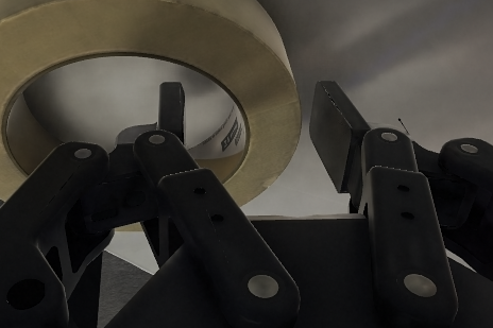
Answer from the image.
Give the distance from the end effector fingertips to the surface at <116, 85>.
I estimate 47 mm.
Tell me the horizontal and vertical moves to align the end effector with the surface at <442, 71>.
Move the gripper 75 mm to the right and 7 mm up.
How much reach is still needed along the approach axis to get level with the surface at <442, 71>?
I'd say 10 mm.
